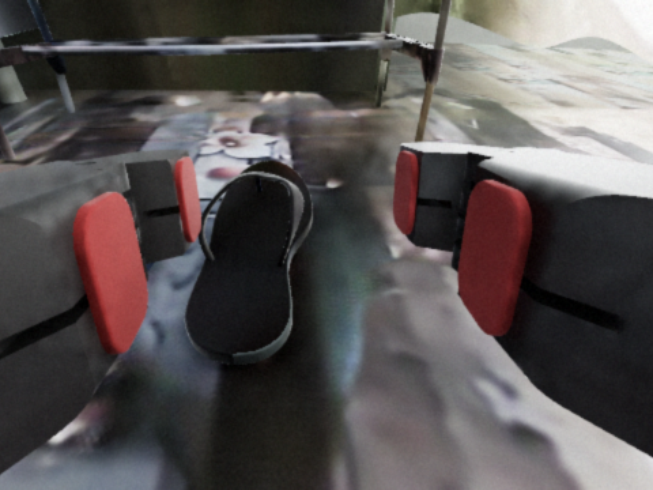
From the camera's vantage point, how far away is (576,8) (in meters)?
0.63

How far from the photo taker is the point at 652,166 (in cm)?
7.8

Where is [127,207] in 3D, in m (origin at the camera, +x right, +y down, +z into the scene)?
(-0.050, -0.009, 0.081)

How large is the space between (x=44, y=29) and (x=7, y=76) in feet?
0.54

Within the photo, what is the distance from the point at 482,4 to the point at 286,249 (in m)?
0.64

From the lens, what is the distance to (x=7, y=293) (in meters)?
0.05

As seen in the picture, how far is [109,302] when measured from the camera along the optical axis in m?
0.07

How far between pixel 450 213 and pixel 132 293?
110 millimetres

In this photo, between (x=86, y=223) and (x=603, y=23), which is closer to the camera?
(x=86, y=223)

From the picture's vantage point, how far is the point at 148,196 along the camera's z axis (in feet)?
0.39

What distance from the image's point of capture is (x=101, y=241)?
0.07 meters

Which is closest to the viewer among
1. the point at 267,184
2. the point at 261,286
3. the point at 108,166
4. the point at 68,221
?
the point at 68,221

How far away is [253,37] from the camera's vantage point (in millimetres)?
545

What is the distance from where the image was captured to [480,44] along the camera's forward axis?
1556 millimetres

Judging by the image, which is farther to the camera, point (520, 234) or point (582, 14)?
point (582, 14)

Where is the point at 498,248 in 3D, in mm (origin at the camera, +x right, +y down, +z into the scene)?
(37, 1, 76)

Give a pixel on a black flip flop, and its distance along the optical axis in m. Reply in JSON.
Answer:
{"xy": [242, 266], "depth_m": 0.271}
